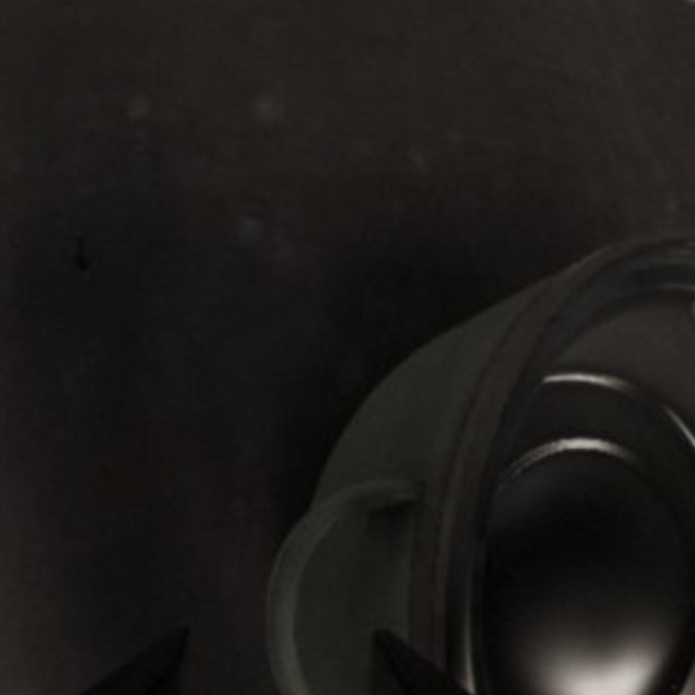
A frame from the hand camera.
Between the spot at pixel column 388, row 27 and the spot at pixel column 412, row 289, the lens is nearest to the spot at pixel column 412, row 289.
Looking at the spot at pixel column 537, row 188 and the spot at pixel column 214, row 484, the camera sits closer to the spot at pixel column 214, row 484.
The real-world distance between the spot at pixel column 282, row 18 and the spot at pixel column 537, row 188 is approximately 16.5cm.
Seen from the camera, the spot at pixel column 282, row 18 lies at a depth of 37.1cm.
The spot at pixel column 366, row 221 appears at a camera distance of 34.3cm.
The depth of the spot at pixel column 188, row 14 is 35.2cm.
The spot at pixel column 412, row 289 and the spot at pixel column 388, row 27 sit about 16.9cm from each other.
